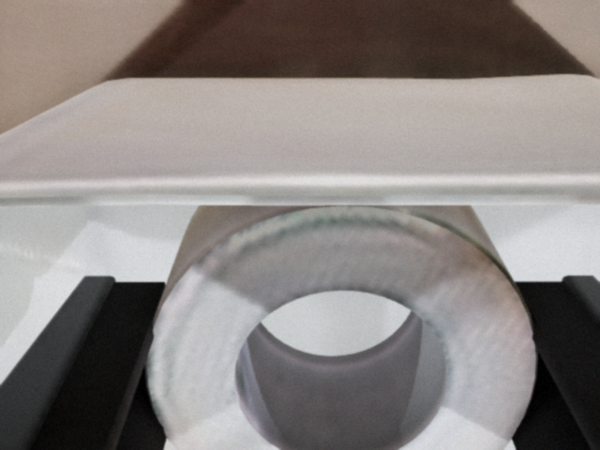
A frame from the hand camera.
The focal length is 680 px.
[request] what is distance of the point at (456, 166) to the camera
I need it in cm. Tell me briefly.
[reply] Roughly 7cm.
[request] depth from camera for the point at (419, 184)
I need it in cm. Tell me briefly.
[reply] Approximately 7cm.
[request] How far from the point at (83, 382) is the point at (400, 233) in cm? Tell me briefly.
[reply] Looks like 4cm.
